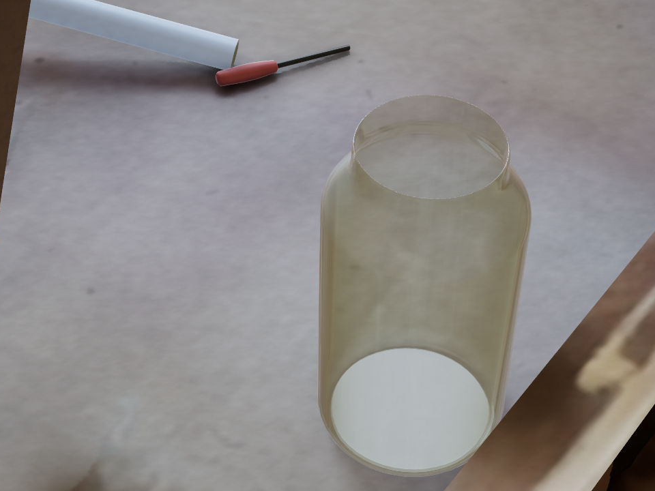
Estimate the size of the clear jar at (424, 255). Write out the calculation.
Physical span ≈ 24.6 cm
Endpoints: (421, 476), (427, 94)
Apparent span = sqrt((427 - 421)^2 + (476 - 94)^2) = 382 px
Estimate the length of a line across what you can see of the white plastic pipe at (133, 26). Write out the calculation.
Physical span ≈ 2.7 cm
Endpoints: (129, 44), (137, 12)
Apparent span = sqrt((137 - 129)^2 + (44 - 12)^2) = 33 px
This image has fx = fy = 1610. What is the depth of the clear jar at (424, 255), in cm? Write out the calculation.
Distance = focal length * physical span / apparent span = 1610 * 24.6 / 382 = 103.7 cm
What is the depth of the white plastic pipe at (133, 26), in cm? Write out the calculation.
Distance = focal length * physical span / apparent span = 1610 * 2.7 / 33 = 131.7 cm
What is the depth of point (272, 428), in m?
1.05
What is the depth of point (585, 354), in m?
1.01
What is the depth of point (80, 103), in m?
1.27
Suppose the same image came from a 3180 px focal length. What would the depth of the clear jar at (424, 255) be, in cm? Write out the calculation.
Distance = focal length * physical span / apparent span = 3180 * 24.6 / 382 = 204.8 cm
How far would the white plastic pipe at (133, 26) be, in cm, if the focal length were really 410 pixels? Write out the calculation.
Distance = focal length * physical span / apparent span = 410 * 2.7 / 33 = 33.5 cm
